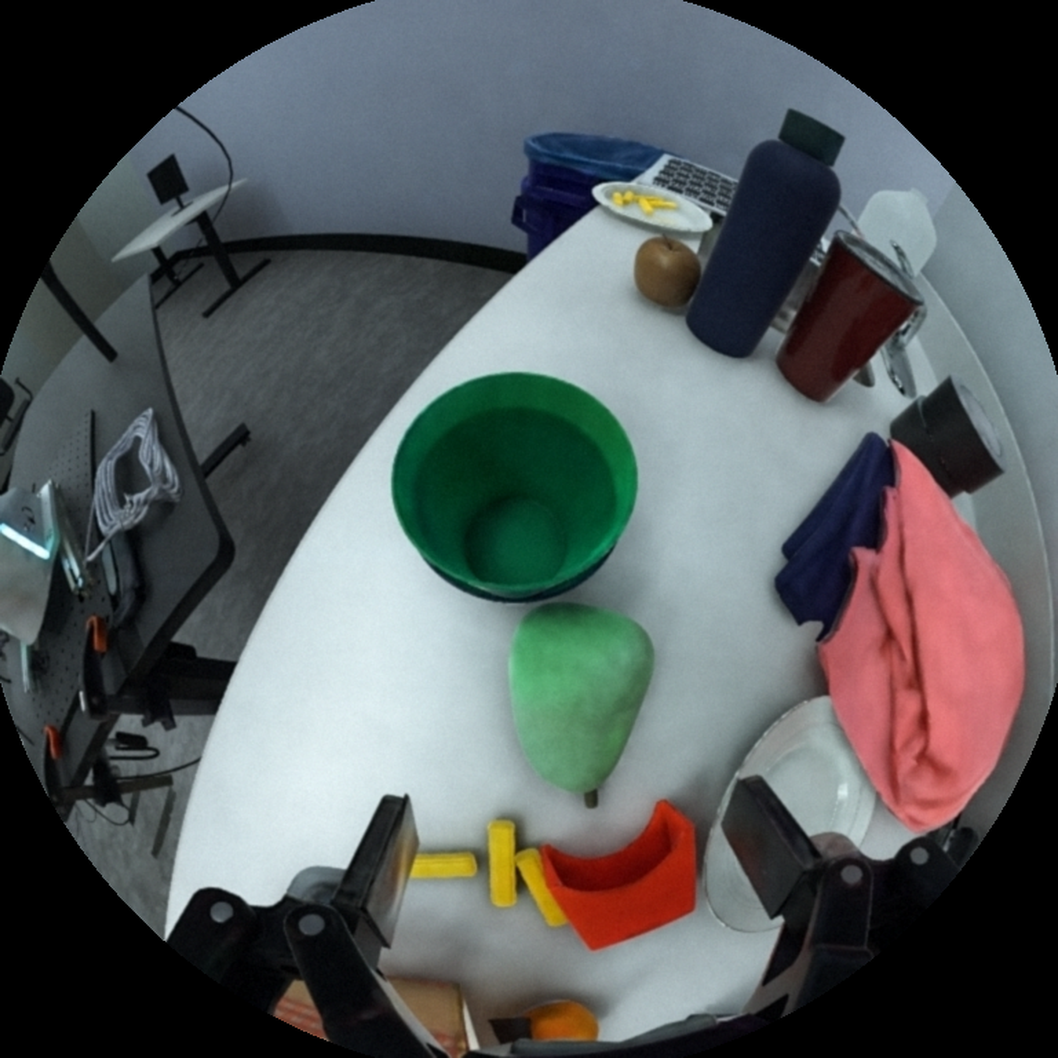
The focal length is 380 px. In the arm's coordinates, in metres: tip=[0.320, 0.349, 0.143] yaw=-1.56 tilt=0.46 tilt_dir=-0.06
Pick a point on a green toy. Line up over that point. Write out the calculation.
Green toy: at (571, 661)
Where the gripper would land: (556, 757)
Gap right in the picture ≈ 0.002 m
Gap up in the picture ≈ 0.040 m
Picture right, in the arm's axes = (cos(yaw), sin(yaw)) = (cos(-1.56), sin(-1.56)) = (0.011, -1.000)
Picture up, in the arm's axes = (-sin(yaw), cos(yaw)) = (1.000, 0.011)
Move = gap right * picture right + gap up * picture up = 0.002 * (0.011, -1.000) + 0.040 * (1.000, 0.011) = (0.040, -0.002) m
Goal = tip + move = (0.320, 0.349) + (0.040, -0.002) = (0.360, 0.347) m
Distance to move = sqrt(0.040^2 + (-0.002)^2) = 0.040 m
Lined up before moving (within 0.02 m)? 0.040 >= 0.02, so no
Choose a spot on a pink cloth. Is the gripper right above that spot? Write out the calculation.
Pink cloth: at (911, 652)
Where the gripper would land: (556, 757)
Gap right in the picture ≈ 0.243 m
Gap up in the picture ≈ 0.014 m
Picture right, in the arm's axes = (cos(yaw), sin(yaw)) = (cos(-1.56), sin(-1.56)) = (0.011, -1.000)
Picture up, in the arm's axes = (-sin(yaw), cos(yaw)) = (1.000, 0.011)
Move = gap right * picture right + gap up * picture up = 0.243 * (0.011, -1.000) + 0.014 * (1.000, 0.011) = (0.017, -0.243) m
Goal = tip + move = (0.320, 0.349) + (0.017, -0.243) = (0.337, 0.106) m
Distance to move = sqrt(0.017^2 + (-0.243)^2) = 0.244 m
Lined up (within 0.02 m)? 0.244 >= 0.02, so no
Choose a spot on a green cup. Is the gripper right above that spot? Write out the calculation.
Green cup: at (537, 480)
Where the gripper would land: (556, 757)
Gap right in the picture ≈ -0.007 m
Gap up in the picture ≈ 0.125 m
Picture right, in the arm's axes = (cos(yaw), sin(yaw)) = (cos(-1.56), sin(-1.56)) = (0.011, -1.000)
Picture up, in the arm's axes = (-sin(yaw), cos(yaw)) = (1.000, 0.011)
Move = gap right * picture right + gap up * picture up = -0.007 * (0.011, -1.000) + 0.125 * (1.000, 0.011) = (0.125, 0.008) m
Goal = tip + move = (0.320, 0.349) + (0.125, 0.008) = (0.445, 0.357) m
Distance to move = sqrt(0.125^2 + 0.008^2) = 0.125 m
Lined up (within 0.02 m)? 0.125 >= 0.02, so no
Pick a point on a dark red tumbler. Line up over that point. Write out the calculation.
Dark red tumbler: at (807, 351)
Where the gripper would land: (556, 757)
Gap right in the picture ≈ 0.224 m
Gap up in the picture ≈ 0.260 m
Picture right, in the arm's axes = (cos(yaw), sin(yaw)) = (cos(-1.56), sin(-1.56)) = (0.011, -1.000)
Picture up, in the arm's axes = (-sin(yaw), cos(yaw)) = (1.000, 0.011)
Move = gap right * picture right + gap up * picture up = 0.224 * (0.011, -1.000) + 0.260 * (1.000, 0.011) = (0.262, -0.221) m
Goal = tip + move = (0.320, 0.349) + (0.262, -0.221) = (0.582, 0.128) m
Distance to move = sqrt(0.262^2 + (-0.221)^2) = 0.343 m
Lined up before moving (within 0.02 m)? 0.343 >= 0.02, so no
